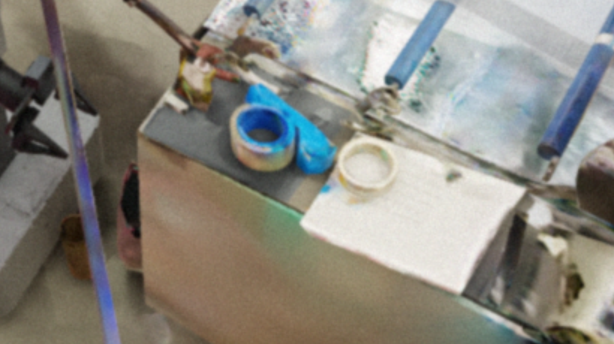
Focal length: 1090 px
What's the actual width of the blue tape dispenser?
0.4 ft.

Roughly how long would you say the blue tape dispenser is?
0.5 ft.

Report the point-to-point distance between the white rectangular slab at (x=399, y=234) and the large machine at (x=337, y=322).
1.0 ft.

